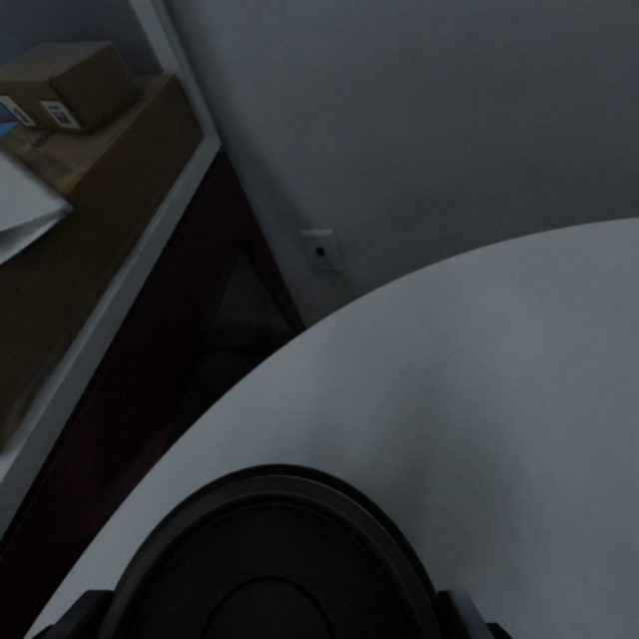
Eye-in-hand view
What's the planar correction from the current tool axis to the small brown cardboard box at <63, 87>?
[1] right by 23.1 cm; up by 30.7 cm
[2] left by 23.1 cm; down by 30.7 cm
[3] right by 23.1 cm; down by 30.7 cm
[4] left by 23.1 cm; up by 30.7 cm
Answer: [4] left by 23.1 cm; up by 30.7 cm
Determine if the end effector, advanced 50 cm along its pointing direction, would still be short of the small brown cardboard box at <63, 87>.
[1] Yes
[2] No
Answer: [2] No
